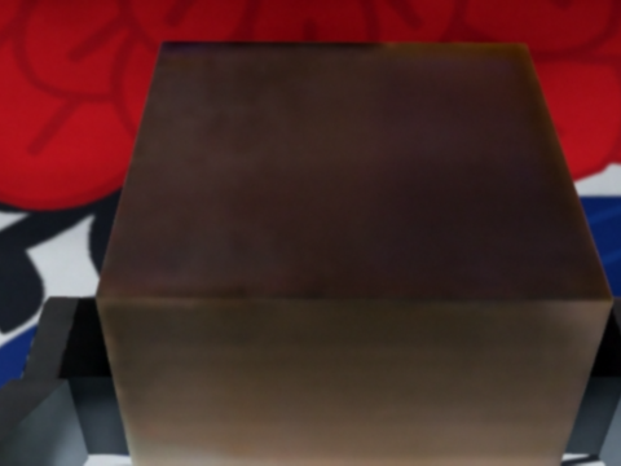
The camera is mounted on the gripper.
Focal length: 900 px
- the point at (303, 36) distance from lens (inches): 7.5
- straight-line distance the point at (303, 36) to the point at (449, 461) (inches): 4.0
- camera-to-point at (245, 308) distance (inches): 4.0
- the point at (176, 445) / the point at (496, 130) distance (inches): 2.4
